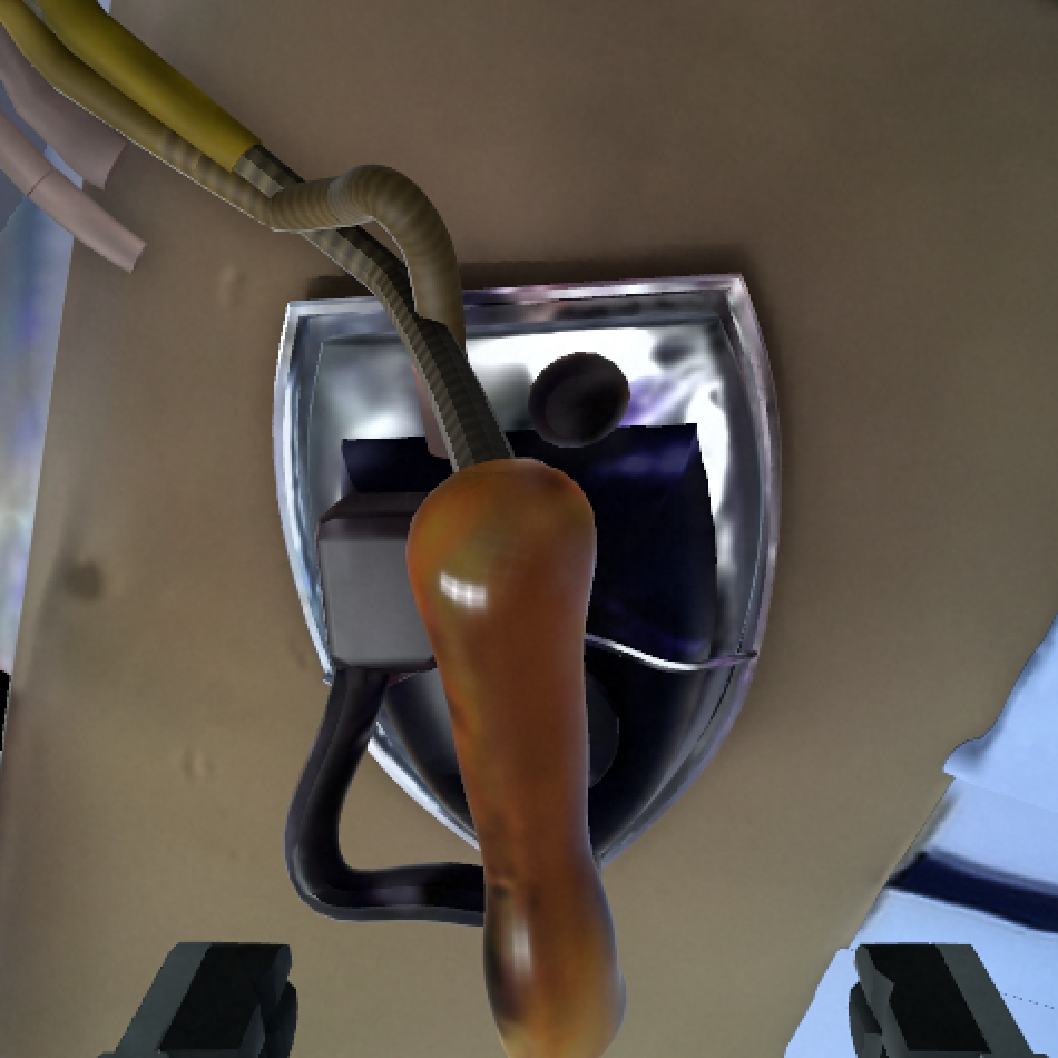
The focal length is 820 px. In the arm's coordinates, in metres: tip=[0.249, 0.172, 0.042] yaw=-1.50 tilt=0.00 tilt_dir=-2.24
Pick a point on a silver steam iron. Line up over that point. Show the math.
Silver steam iron: pixel (544, 738)
Going straight down, the gripper lands at: (571, 750)
Error right in the picture: about -0.005 m
Error up in the picture: about 0.007 m
Picture right, in the arm's axes = (cos(yaw), sin(yaw)) = (cos(-1.50), sin(-1.50)) = (0.071, -0.997)
Picture up, in the arm's axes = (-sin(yaw), cos(yaw)) = (0.997, 0.071)
Move = error right * picture right + error up * picture up = -0.005 * (0.071, -0.997) + 0.007 * (0.997, 0.071) = (0.007, 0.005) m
Goal = tip + move = (0.249, 0.172) + (0.007, 0.005) = (0.256, 0.177) m
Length of the move = sqrt(0.007^2 + 0.005^2) = 0.009 m
Already lined up (within 0.02 m)? 0.009 < 0.02, so yes
